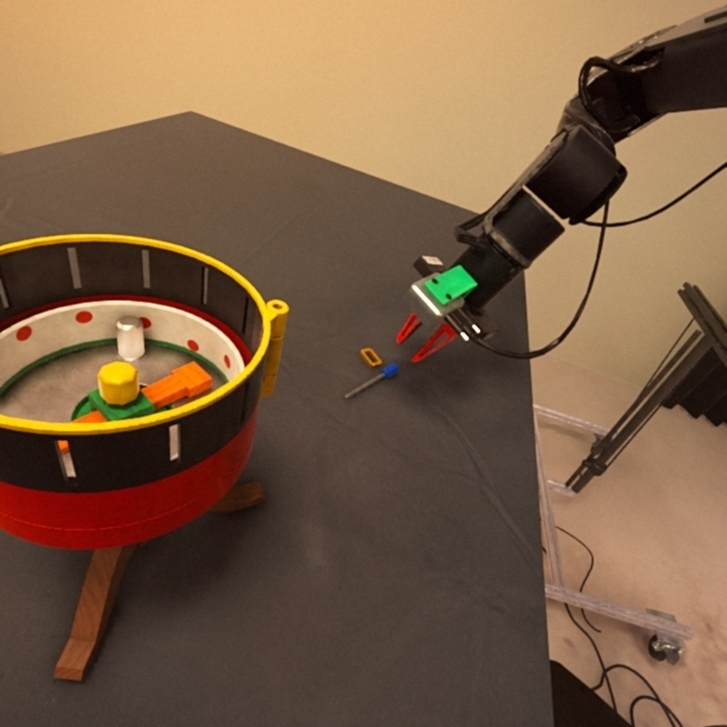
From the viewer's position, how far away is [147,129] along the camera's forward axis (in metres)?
0.951

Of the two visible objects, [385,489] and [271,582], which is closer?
[271,582]

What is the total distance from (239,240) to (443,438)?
1.465ft

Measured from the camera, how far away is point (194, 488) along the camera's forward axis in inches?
8.29

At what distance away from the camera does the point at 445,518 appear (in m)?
0.408

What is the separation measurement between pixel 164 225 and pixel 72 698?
0.594 meters

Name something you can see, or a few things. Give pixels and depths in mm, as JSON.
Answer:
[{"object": "curved wall", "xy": [125, 506], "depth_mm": 190}, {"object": "white ring band", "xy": [207, 345], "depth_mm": 284}, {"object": "pedestal", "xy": [76, 648], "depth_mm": 260}]

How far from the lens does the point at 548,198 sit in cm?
39.8

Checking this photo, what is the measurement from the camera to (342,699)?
286 mm

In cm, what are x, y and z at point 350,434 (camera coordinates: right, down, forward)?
(-1.3, 7.4, 45.4)

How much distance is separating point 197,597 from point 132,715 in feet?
0.225

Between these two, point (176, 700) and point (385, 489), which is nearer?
point (176, 700)

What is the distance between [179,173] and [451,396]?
0.662 metres

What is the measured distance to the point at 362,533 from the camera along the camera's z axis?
0.376 metres

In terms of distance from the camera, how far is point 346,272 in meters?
0.706

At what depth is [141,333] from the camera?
0.276 m

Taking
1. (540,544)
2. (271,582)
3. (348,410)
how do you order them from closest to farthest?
(271,582) → (540,544) → (348,410)

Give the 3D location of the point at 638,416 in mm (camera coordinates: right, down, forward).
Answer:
(848, 162, 1361)
